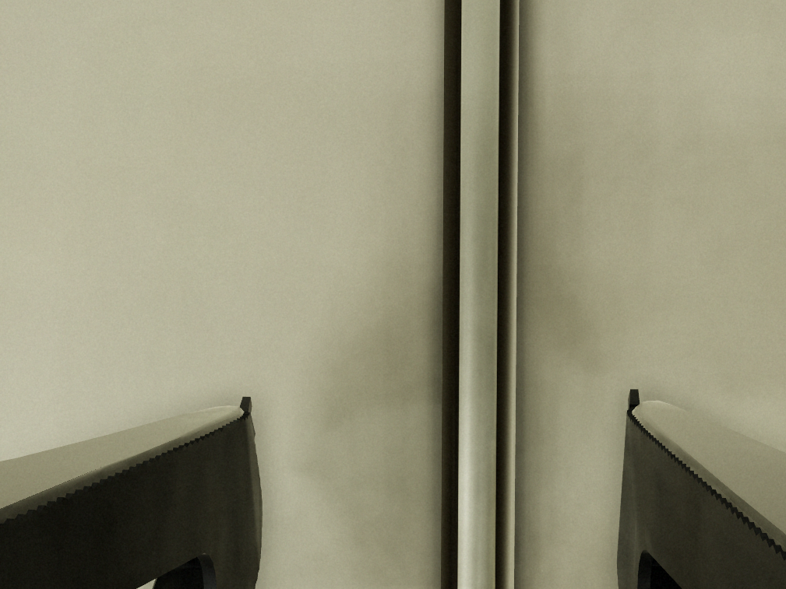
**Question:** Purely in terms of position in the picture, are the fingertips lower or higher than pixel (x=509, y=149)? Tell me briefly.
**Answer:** In the picture, the fingertips appear lower than pixel (x=509, y=149).

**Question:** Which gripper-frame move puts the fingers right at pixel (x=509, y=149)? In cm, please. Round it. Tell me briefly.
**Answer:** Move the gripper 1 centimetre to the right, 3 centimetres up and 2 centimetres forward.

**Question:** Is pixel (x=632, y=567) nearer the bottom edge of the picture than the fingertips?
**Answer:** Yes.

